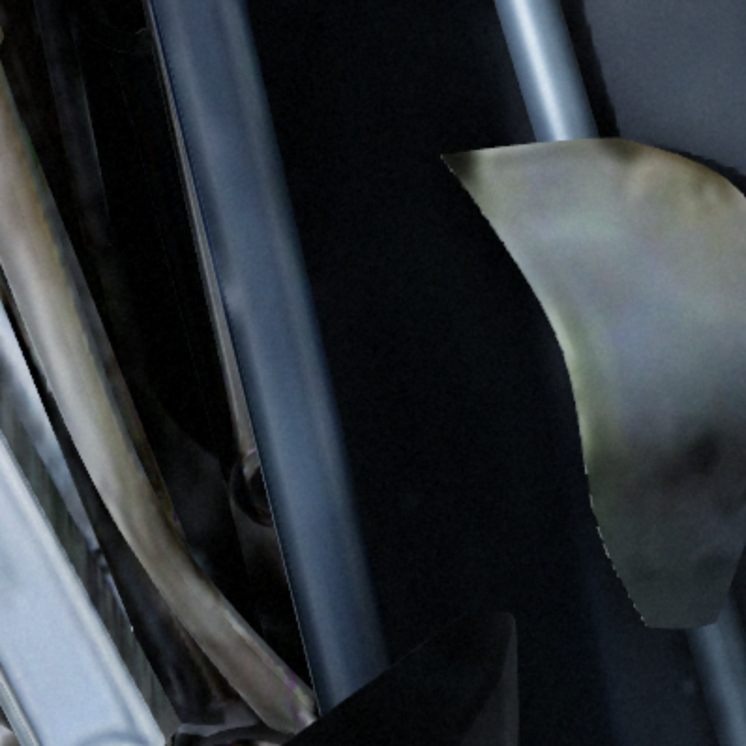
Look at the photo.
To grab pixel (169, 21), do I steer left or right?
A. right
B. left
Answer: B.
Should you shift left or right to be lined up with pixel (212, 310)?
A. right
B. left
Answer: B.
What's the tool-frame vertical offset between the gripper's line and pixel (660, 192)?
A. 26mm down
B. 26mm up
Answer: B.
